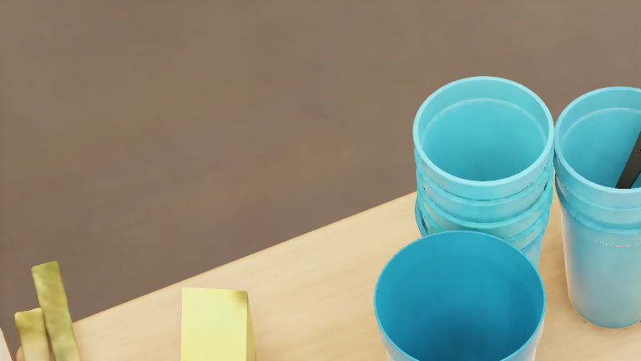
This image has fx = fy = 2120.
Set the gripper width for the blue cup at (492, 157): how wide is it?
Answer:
About 0.07 m
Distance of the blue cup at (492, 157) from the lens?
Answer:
About 1.20 m
